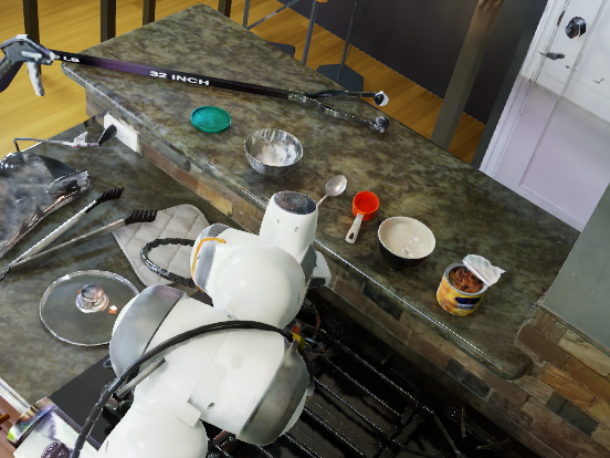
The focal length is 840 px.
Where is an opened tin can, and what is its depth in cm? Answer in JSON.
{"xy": [454, 303], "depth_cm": 156.4}
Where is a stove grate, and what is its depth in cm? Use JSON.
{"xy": [219, 453], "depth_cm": 142.3}
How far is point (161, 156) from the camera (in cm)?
193.2
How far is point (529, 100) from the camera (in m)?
3.124
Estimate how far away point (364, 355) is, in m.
1.692
